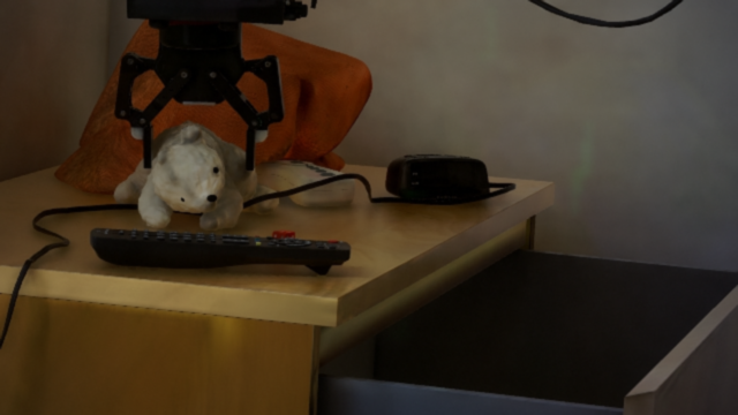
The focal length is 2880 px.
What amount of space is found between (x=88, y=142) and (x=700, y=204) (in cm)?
66.0

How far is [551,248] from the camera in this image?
3.10 m

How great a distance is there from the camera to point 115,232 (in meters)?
2.36

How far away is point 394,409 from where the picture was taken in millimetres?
2283

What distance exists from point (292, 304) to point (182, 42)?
39.5 centimetres

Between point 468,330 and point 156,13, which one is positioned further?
point 468,330

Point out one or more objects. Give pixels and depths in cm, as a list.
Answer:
- black alarm clock (407, 181): 281.1 cm
- black tv remote (174, 248): 233.0 cm
- white plush animal (212, 172): 253.2 cm

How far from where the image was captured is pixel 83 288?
2309mm

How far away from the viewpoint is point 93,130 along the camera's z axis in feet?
9.51

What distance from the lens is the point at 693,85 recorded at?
303.6 cm

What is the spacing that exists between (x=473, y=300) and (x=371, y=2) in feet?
1.16

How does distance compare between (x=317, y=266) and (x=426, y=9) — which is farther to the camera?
(x=426, y=9)

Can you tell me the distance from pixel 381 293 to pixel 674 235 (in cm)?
75.5

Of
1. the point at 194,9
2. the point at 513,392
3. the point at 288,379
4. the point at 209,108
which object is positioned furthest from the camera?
the point at 513,392

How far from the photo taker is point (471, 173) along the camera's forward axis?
2846mm

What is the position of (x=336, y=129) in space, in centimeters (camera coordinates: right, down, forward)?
(-3.3, -7.8, 286.8)

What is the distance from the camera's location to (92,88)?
3174 mm

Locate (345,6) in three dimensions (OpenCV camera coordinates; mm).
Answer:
(-26, -219, 3133)
